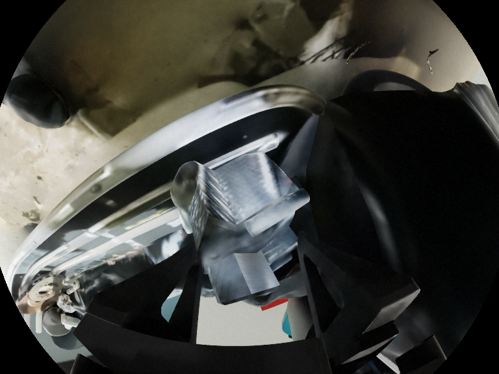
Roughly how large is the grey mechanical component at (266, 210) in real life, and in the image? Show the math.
Physical size ≈ 5.8 cm
Opposite edges: (194, 242), (307, 193)
Apparent size = √((307 - 194)² + (242 - 193)²) = 123 px
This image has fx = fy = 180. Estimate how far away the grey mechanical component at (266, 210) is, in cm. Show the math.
Distance = focal length × physical size / apparent size = 180 × 5.8 / 123 = 8.5 cm
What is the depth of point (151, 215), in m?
0.159
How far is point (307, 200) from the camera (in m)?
0.083
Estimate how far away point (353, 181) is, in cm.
9.0
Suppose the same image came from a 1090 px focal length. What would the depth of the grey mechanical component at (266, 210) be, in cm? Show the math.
Distance = focal length × physical size / apparent size = 1090 × 5.8 / 123 = 51.4 cm
